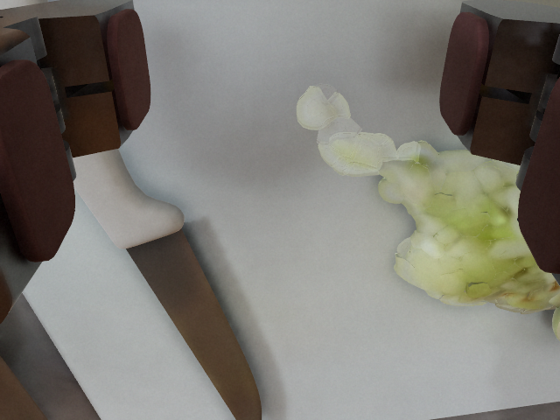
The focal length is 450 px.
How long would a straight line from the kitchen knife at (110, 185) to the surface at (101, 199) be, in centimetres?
1.0
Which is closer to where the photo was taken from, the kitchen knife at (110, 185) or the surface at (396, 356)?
kitchen knife at (110, 185)
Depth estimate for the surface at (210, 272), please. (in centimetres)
27.1
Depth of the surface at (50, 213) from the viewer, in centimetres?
7.4
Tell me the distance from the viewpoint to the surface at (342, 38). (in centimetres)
20.5
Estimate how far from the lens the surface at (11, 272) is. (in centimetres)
6.5
